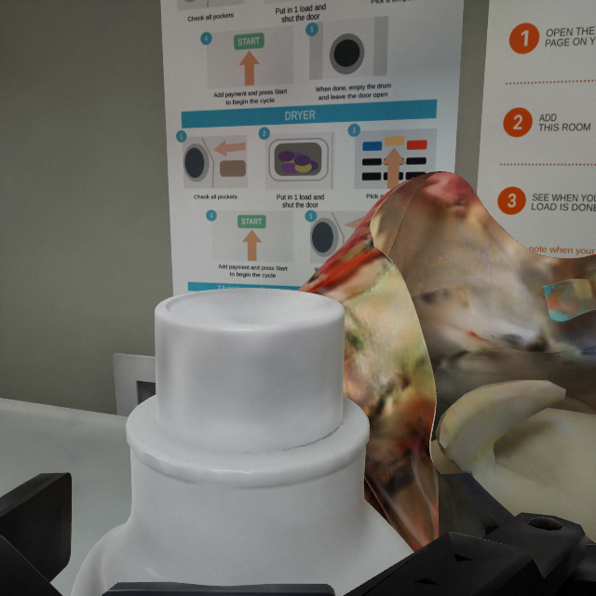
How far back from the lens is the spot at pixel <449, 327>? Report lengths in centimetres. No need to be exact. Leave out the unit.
53
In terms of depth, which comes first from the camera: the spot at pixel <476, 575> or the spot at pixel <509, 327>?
spot at pixel <476, 575>
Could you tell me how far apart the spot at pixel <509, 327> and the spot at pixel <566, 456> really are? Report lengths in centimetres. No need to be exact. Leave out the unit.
14
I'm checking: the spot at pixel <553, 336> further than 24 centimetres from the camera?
Yes.
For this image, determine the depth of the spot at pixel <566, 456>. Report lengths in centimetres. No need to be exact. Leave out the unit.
36
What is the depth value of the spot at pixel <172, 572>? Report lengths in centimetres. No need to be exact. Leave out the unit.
13
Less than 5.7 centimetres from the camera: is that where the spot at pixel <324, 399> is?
No.
